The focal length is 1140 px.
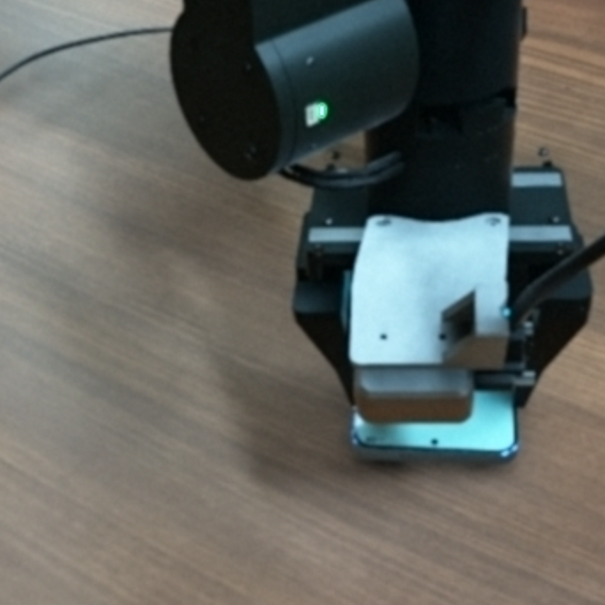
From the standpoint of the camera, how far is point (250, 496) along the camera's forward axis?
1.565ft

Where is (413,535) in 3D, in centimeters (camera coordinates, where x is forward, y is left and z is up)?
(45.6, -4.5, -9.4)

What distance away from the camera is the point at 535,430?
0.497m

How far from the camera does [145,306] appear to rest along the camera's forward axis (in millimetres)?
582

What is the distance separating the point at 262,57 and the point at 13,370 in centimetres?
27.3

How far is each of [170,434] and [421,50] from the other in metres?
0.213

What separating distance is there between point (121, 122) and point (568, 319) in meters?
0.384

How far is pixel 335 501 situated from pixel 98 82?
41.2cm

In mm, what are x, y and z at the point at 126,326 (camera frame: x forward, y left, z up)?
(570, 89, -12)

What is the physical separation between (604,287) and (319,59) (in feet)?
0.917

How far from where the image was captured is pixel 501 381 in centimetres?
38.9

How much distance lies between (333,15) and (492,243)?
10.7 centimetres

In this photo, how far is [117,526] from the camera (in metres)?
0.468

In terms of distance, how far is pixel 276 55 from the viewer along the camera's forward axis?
0.335 meters

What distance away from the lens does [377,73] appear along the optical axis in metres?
0.357

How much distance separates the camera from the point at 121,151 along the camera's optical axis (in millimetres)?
703

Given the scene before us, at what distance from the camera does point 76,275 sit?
606 mm

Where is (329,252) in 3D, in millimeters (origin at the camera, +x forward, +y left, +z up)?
(433, -10, 19)
